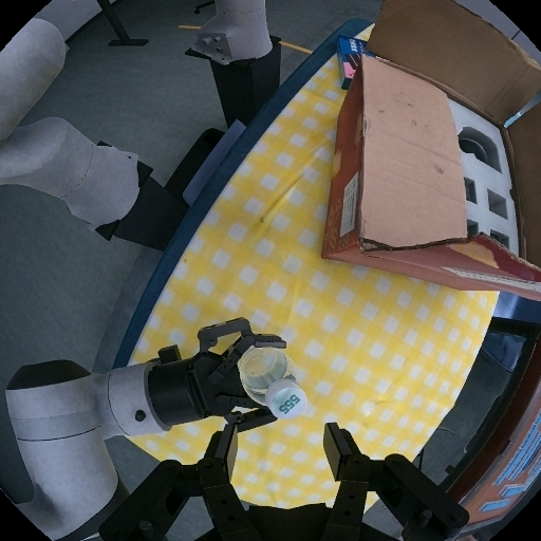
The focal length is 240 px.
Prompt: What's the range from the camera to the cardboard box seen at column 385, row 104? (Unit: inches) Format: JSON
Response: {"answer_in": 9}

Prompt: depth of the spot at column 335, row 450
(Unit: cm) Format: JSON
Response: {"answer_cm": 10}

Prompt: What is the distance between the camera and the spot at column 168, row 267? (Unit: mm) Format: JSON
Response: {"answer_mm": 403}

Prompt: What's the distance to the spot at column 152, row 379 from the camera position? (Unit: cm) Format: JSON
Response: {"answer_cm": 22}

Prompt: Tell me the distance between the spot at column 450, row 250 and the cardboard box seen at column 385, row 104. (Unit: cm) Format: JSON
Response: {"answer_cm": 26}

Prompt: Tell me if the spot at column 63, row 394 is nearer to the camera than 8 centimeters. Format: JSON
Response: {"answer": false}

